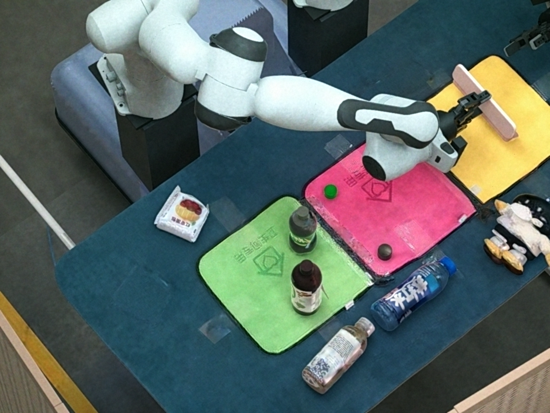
The true width of the drink bottle located at <343, 357> is 0.07 m.
The true width of the white snack packet is 0.10 m.
The estimated length of the drink bottle located at <343, 357> is 0.17 m.
To grasp the blue water bottle located at <427, 277>, the gripper must open about 0.06 m.
The longest measurement of the blue water bottle located at <427, 277> is around 0.19 m.
